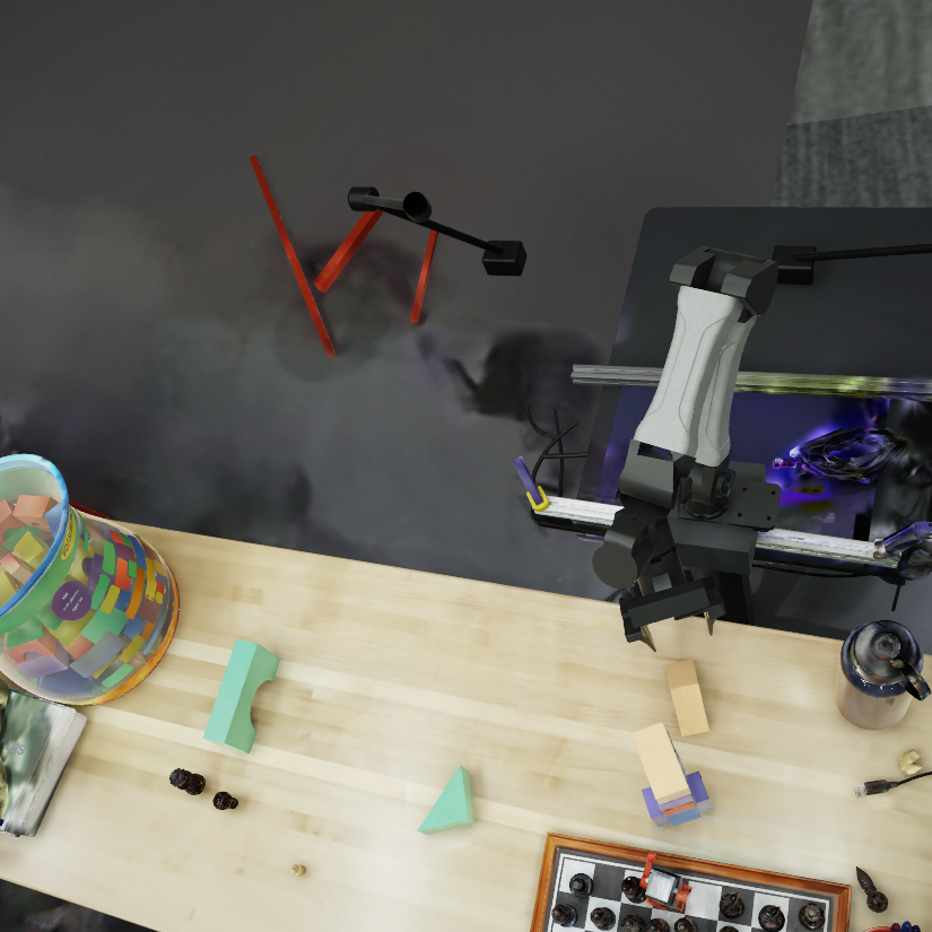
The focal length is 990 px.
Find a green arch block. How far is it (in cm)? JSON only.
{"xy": [244, 673], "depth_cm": 143.3}
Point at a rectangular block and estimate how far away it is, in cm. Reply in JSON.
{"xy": [688, 682], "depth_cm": 128.8}
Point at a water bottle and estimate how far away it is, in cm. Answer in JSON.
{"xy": [885, 708], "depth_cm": 114.4}
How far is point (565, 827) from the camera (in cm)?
130.5
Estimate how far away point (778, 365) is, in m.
1.630
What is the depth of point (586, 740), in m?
1.342
